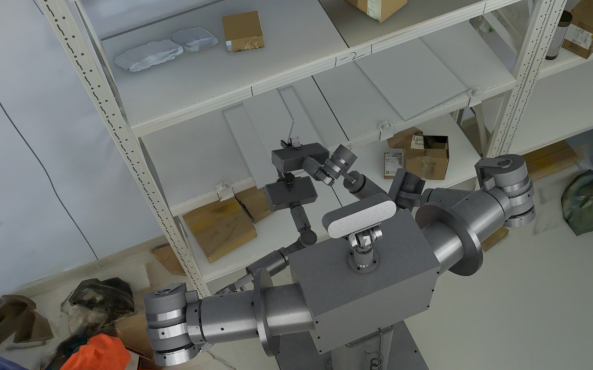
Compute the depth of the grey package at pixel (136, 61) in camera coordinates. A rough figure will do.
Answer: 1.9 m.
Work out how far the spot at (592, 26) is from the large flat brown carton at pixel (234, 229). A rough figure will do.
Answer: 1.6 m.
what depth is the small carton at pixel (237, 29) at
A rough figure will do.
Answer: 1.9 m.
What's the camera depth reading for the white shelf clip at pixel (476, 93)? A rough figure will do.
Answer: 2.4 m.
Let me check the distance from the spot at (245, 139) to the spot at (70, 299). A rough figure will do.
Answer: 1.2 m.
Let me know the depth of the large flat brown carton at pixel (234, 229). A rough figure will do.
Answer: 2.8 m.
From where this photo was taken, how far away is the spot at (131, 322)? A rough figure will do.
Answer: 2.9 m.
